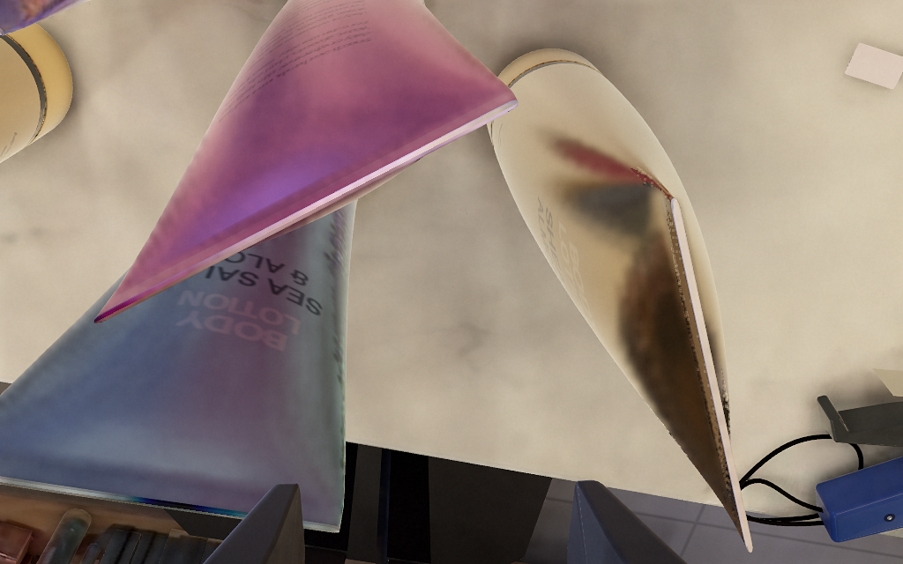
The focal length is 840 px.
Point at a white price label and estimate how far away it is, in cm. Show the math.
Pixel: (885, 63)
Opposite edges: (870, 81), (881, 49)
Span in the image = √((881 - 870)² + (81 - 49)²) = 34 px
Physical span ≈ 1.2 cm
Distance = focal length × physical span / span in the image = 840 × 1.2 / 34 = 29.6 cm
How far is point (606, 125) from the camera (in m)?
0.183
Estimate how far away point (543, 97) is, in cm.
24.1
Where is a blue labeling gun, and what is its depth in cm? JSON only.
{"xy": [867, 497], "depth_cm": 37.7}
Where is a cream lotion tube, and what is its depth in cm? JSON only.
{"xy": [565, 141], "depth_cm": 19.3}
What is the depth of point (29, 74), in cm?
27.5
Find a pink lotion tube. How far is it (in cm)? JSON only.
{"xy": [276, 142], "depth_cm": 14.2}
